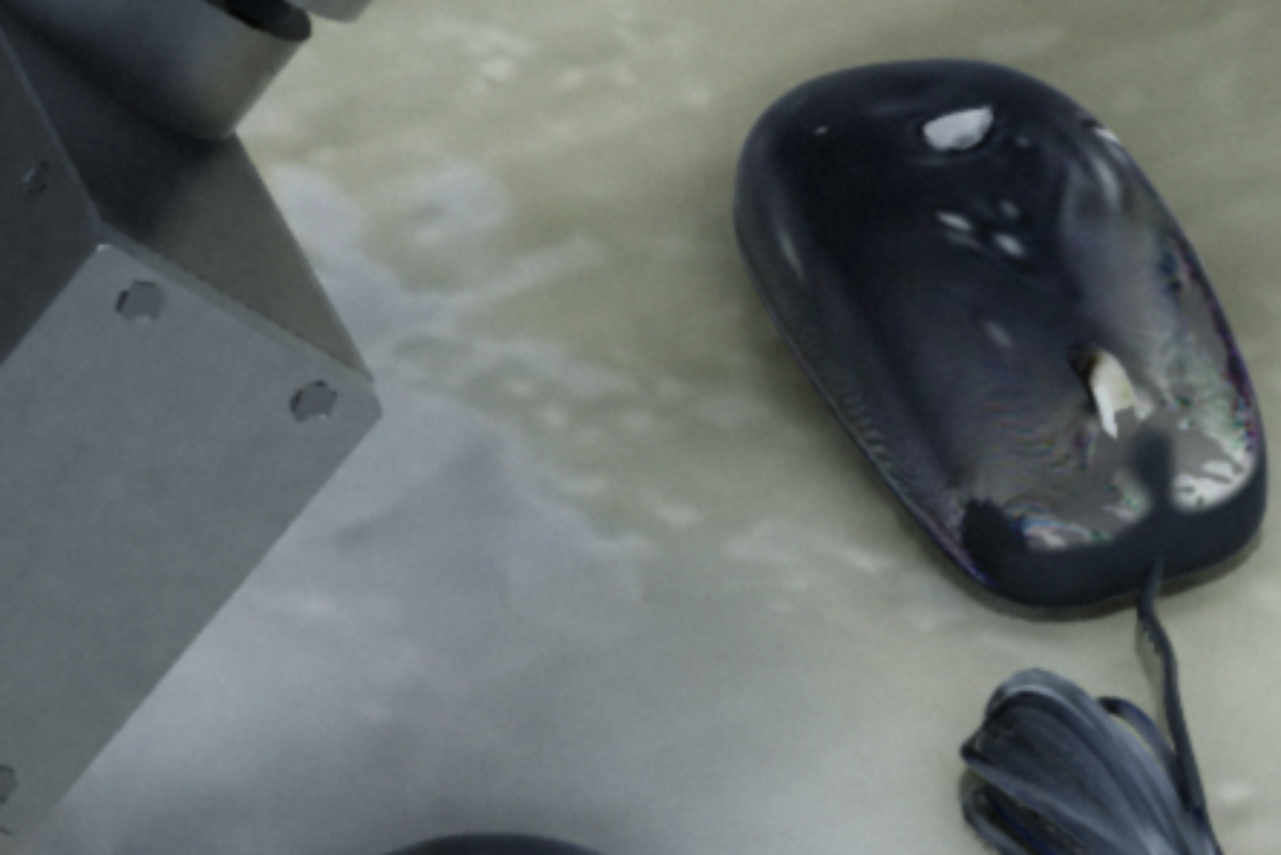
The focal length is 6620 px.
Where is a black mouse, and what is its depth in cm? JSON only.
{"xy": [937, 344], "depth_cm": 102.0}
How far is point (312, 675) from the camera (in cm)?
99.9
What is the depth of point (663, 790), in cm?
99.2
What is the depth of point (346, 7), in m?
0.772
